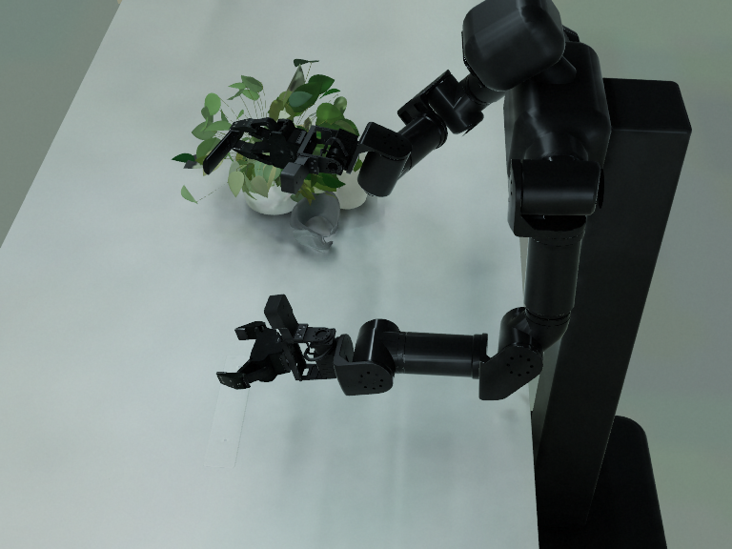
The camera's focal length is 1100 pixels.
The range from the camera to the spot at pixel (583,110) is 1.78 m.
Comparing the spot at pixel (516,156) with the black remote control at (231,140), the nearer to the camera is the spot at pixel (516,156).
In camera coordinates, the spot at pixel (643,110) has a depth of 1.87 m.
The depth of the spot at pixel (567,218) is 1.76 m.
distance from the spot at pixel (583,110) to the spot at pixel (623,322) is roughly 0.52 m
